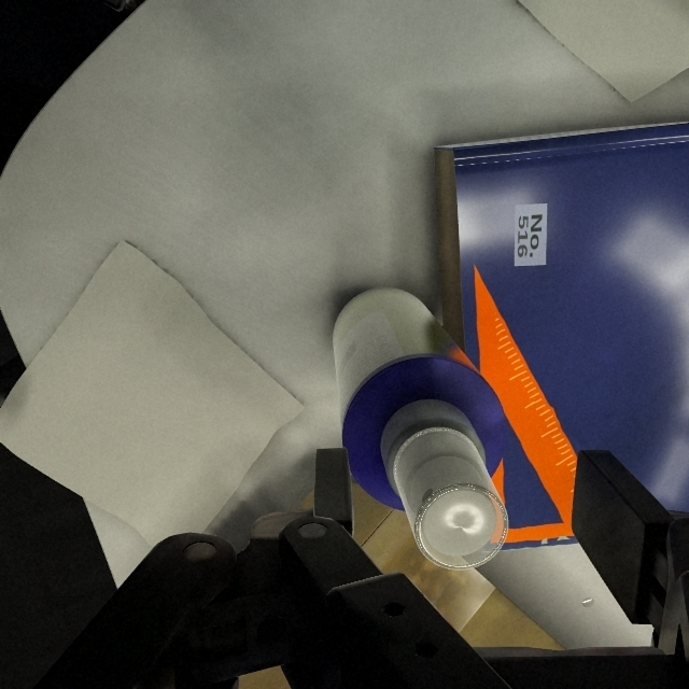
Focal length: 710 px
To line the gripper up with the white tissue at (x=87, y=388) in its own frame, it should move 149 millimetres to the left and 35 millimetres down.
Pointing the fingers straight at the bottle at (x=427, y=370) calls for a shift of 1 millimetre to the left and 14 millimetres up.
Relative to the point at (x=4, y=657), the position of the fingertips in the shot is higher.
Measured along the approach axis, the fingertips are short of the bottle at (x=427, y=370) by 44 millimetres.
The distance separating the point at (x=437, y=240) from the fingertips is 188 millimetres.
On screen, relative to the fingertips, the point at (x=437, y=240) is higher.
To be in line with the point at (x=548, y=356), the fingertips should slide 65 millimetres to the right.
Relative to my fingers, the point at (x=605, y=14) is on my right.
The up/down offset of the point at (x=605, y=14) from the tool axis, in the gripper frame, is 136 millimetres up.
